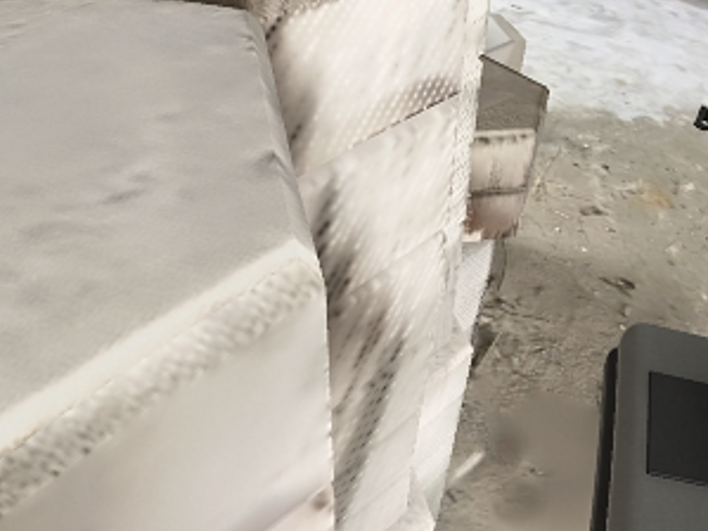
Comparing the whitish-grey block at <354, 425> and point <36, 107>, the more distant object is the whitish-grey block at <354, 425>.
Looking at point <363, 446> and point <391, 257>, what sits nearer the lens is point <391, 257>.
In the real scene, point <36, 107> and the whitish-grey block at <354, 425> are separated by 281 mm, point to point.
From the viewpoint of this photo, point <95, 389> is 111 mm away.
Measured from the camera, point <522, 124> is 755 mm away.
